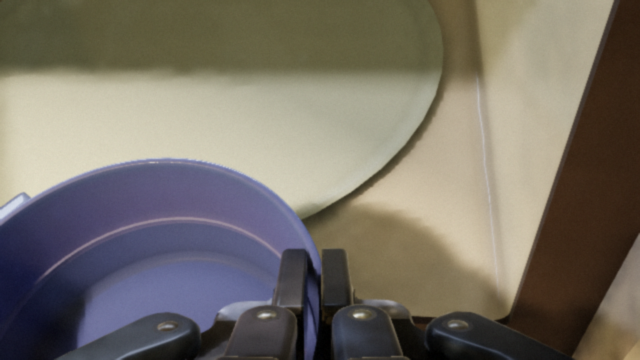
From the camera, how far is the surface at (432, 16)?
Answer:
Approximately 38.8cm.
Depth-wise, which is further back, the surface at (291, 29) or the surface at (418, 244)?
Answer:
The surface at (291, 29).
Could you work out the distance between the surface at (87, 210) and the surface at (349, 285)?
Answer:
Approximately 9.6cm.
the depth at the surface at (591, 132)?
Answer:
Approximately 16.8cm.
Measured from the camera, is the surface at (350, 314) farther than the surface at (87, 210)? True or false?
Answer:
False.
